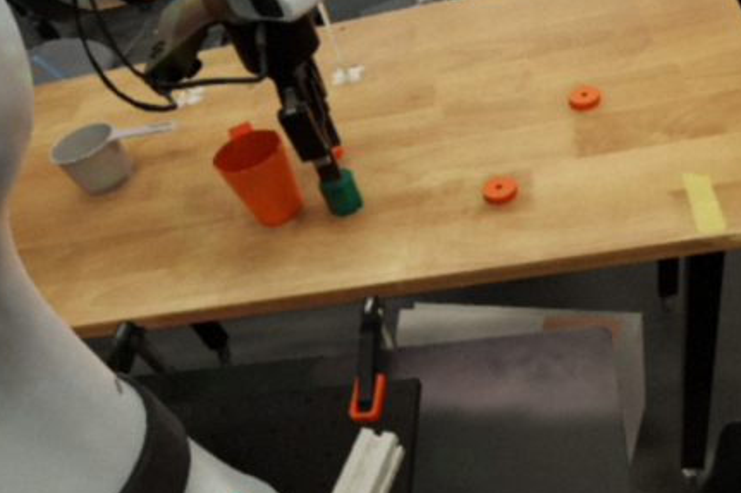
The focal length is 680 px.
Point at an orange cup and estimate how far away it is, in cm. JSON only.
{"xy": [263, 188], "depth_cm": 72.3}
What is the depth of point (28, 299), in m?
0.259
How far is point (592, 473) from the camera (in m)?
0.464
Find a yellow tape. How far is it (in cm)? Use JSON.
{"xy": [709, 227], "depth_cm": 63.0}
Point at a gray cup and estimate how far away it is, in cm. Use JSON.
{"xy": [95, 172], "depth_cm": 86.8}
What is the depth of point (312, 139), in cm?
63.7
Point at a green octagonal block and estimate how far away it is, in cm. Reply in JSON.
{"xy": [348, 203], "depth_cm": 74.5}
